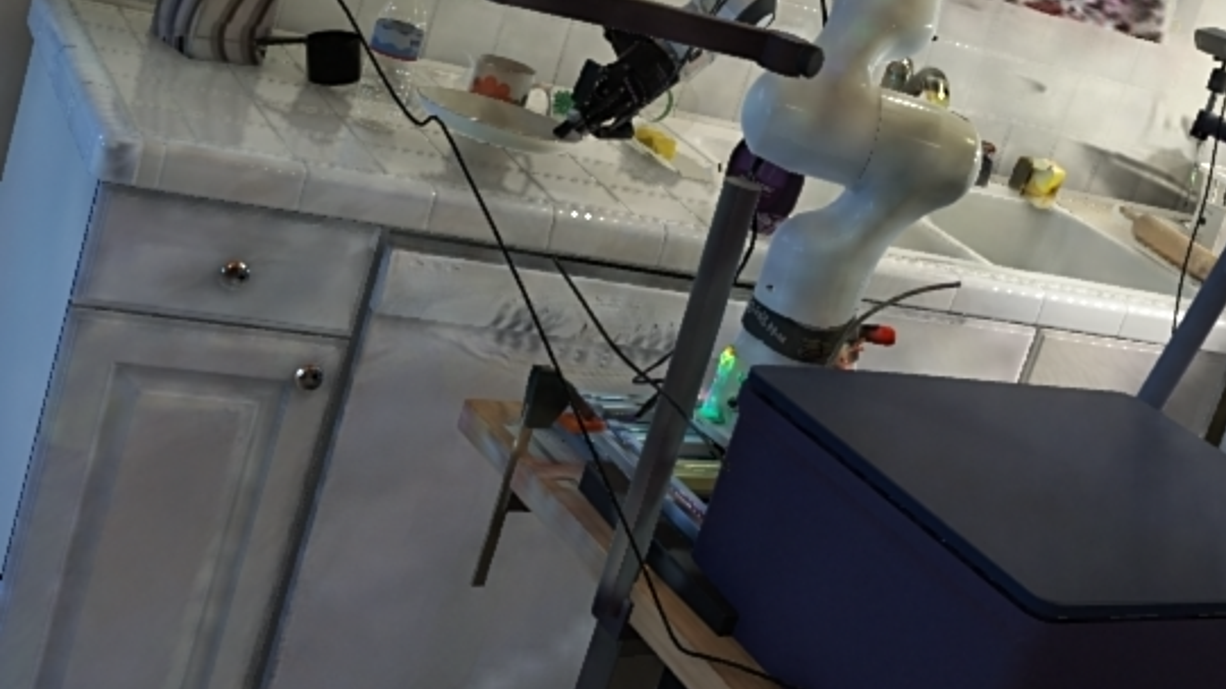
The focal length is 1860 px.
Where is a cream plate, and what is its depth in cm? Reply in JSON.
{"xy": [501, 132], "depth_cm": 225.5}
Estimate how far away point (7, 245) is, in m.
2.464
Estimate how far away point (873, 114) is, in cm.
187.8
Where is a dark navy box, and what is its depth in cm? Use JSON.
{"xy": [1020, 490], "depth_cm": 156.4}
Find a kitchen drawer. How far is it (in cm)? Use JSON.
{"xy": [209, 241], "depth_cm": 210.8}
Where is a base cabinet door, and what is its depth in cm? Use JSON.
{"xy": [193, 420], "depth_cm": 217.4}
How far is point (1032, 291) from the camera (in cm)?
265.7
